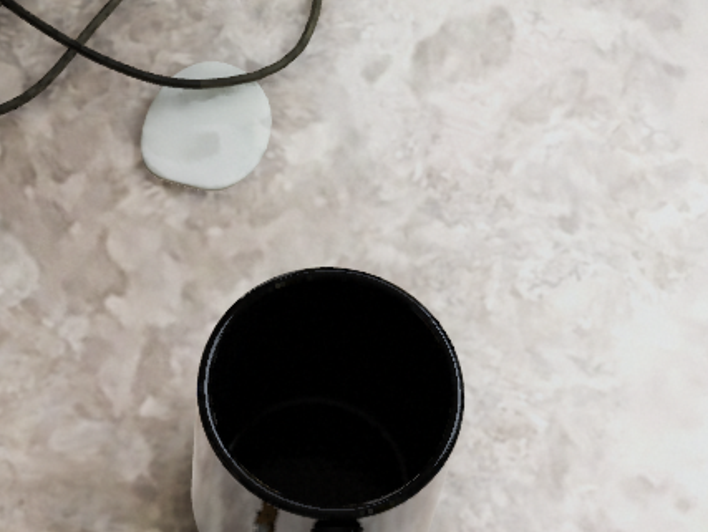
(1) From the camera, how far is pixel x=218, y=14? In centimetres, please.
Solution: 109.5 cm
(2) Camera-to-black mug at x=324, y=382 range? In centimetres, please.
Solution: 102.8 cm
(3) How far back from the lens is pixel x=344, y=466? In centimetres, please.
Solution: 102.3 cm
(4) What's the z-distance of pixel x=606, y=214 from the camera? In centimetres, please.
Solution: 107.4 cm
